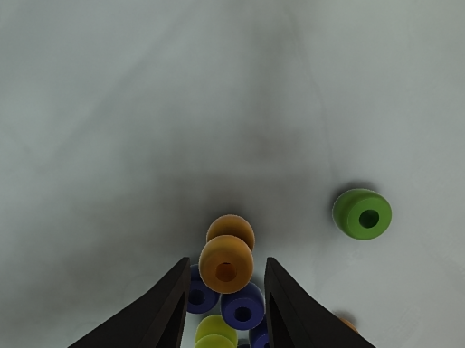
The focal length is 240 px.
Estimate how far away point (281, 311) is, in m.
0.079
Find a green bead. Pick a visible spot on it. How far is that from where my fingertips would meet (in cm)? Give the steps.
Where the fingertips would meet: pixel (227, 268), depth ≈ 11.2 cm
Green bead: pixel (360, 218), depth ≈ 14.6 cm
Ahead = object depth − fingertip depth = 14.6 − 11.2 = 3.4 cm
Right of the fingertips ≈ 8.0 cm
Down from the fingertips ≈ -2.1 cm
Distance = √(ahead² + right² + down²) = √(3.4² + 8.0² + (-2.1)²) = 8.9 cm
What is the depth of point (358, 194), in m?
0.132
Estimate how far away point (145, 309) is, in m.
0.067
